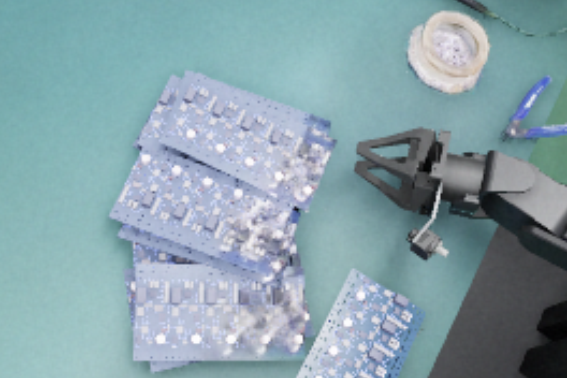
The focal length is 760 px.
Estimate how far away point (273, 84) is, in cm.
97.9
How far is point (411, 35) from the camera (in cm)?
104.8
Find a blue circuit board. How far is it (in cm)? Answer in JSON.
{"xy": [364, 361], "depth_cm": 87.2}
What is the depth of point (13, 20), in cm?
92.5
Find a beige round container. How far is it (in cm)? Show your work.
Location: (434, 65)
Edge pixels: (420, 31), (485, 63)
Size in the image = √((485 - 420)² + (63 - 31)²) = 72 px
Physical size ≈ 9.7 cm
Distance = focal length × physical size / size in the image = 760 × 9.7 / 72 = 102.4 cm
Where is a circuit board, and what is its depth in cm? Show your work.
Location: (254, 142)
Edge pixels: (178, 106), (322, 176)
Size in the image = √((322 - 178)² + (176 - 106)²) = 160 px
Physical size ≈ 18.8 cm
Distance = focal length × physical size / size in the image = 760 × 18.8 / 160 = 89.3 cm
